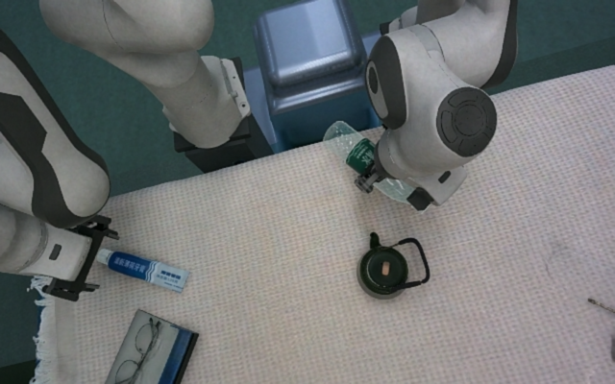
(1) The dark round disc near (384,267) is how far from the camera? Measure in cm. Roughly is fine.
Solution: Measured from the camera, the dark round disc near (384,267) is 70 cm away.
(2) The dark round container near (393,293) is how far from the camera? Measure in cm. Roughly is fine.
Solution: Measured from the camera, the dark round container near (393,293) is 71 cm away.
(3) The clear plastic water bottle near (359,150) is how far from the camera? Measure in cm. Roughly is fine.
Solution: Measured from the camera, the clear plastic water bottle near (359,150) is 73 cm away.
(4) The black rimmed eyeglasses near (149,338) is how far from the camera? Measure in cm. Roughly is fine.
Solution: Measured from the camera, the black rimmed eyeglasses near (149,338) is 78 cm away.
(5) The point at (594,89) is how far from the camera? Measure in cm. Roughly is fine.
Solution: Measured from the camera, the point at (594,89) is 82 cm away.
